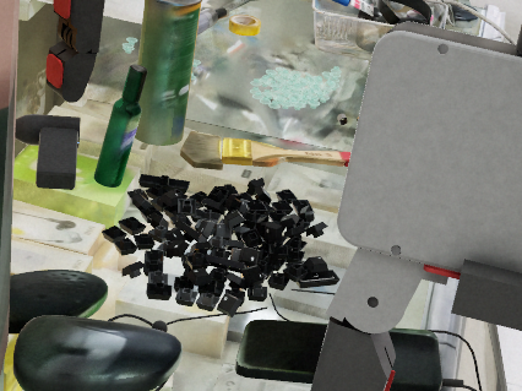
closer to viewer the black computer mouse at x=61, y=343 vs the wooden paintbrush at x=266, y=155:
The black computer mouse
line length the wooden paintbrush at x=266, y=155 to the black keycap at x=197, y=276:
0.3 m
